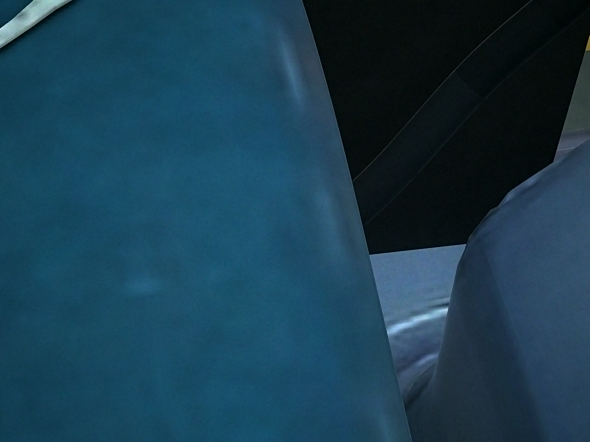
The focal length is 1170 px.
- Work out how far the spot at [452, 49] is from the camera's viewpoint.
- 0.52 m, roughly.
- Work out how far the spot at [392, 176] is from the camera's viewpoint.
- 0.41 m, roughly.
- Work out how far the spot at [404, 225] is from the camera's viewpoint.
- 0.62 m, roughly.
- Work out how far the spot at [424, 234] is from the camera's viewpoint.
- 0.63 m, roughly.
